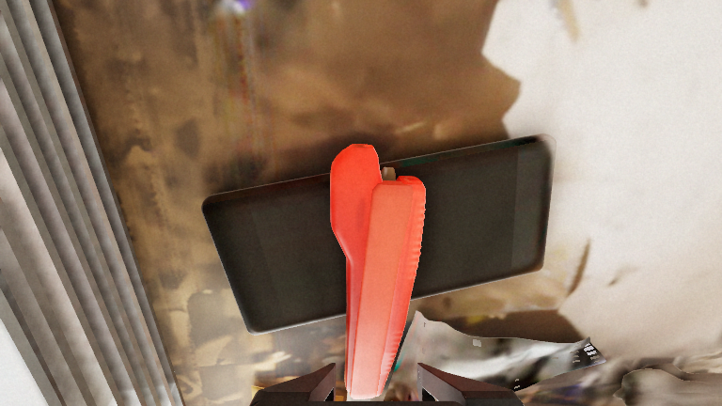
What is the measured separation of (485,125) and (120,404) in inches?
8.07

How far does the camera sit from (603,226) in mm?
200

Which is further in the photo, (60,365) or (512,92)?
(512,92)

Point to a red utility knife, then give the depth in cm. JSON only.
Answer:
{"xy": [380, 245], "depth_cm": 14.6}

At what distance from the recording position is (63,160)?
119 mm

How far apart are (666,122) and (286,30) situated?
0.658ft

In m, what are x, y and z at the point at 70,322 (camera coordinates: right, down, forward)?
(-0.105, 0.043, 0.120)

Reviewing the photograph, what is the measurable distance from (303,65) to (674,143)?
20.5 centimetres

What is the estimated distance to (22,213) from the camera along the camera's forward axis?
10.2 centimetres

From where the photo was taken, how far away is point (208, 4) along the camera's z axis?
12.6 cm

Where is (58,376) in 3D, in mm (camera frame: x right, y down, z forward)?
(-105, 60, 116)

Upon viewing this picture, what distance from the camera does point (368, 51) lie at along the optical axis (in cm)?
14.1

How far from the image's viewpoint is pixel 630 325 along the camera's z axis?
0.241 m

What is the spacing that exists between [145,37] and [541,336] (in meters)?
0.279

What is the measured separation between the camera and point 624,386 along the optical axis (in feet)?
0.809

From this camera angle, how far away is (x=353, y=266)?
15.1cm

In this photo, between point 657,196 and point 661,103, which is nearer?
point 661,103

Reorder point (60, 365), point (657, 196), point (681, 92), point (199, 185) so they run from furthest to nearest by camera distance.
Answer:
point (657, 196), point (681, 92), point (199, 185), point (60, 365)
